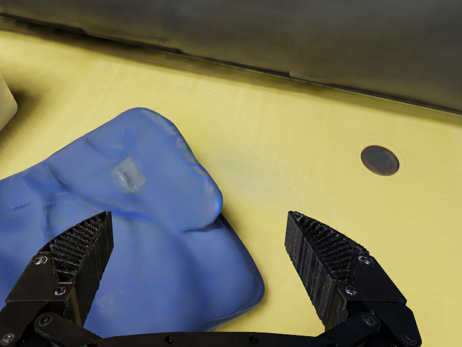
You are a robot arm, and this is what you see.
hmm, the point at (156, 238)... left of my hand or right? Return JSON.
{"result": "left"}
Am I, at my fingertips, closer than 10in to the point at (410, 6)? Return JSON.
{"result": false}
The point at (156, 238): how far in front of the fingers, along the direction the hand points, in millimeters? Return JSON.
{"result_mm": 109}
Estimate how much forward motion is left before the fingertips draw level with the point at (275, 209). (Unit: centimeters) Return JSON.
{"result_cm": 19.8}
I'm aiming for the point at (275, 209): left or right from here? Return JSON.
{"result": "right"}
